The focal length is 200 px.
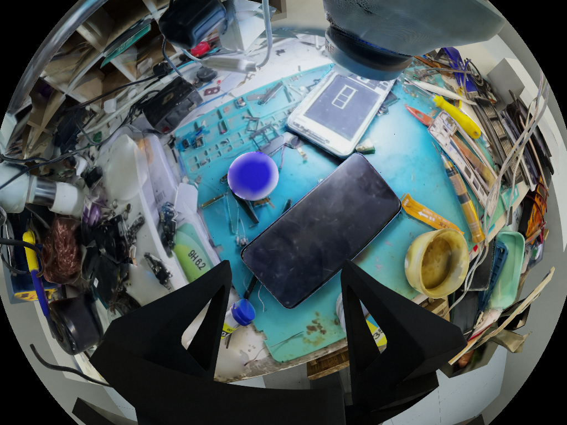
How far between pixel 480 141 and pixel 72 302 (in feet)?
1.990

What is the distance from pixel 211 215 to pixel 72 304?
0.220 metres

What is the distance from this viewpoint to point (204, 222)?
207 mm

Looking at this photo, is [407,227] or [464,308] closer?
[407,227]

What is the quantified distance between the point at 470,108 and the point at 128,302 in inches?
20.60

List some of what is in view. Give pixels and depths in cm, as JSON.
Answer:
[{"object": "yellow tub", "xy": [440, 266], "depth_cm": 17.6}, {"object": "blue round cap", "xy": [252, 167], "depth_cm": 19.0}, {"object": "mint green tray", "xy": [503, 238], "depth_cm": 25.1}]

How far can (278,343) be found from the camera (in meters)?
0.188

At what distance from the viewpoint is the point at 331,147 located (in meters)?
0.193

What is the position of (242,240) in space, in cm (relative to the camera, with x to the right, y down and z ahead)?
(-4.0, 2.8, 19.7)

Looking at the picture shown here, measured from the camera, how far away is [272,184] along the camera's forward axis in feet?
0.614

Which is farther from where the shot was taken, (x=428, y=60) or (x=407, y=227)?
(x=428, y=60)

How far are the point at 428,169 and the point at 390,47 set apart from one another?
0.174m

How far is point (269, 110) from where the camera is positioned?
8.54 inches

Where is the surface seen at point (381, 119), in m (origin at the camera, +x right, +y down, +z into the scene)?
(0.118, -0.112, 0.208)

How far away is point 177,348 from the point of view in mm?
52

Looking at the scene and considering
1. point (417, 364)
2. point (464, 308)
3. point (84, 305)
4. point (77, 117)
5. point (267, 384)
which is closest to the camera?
point (417, 364)

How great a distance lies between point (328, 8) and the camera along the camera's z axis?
0.225ft

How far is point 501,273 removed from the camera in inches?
9.93
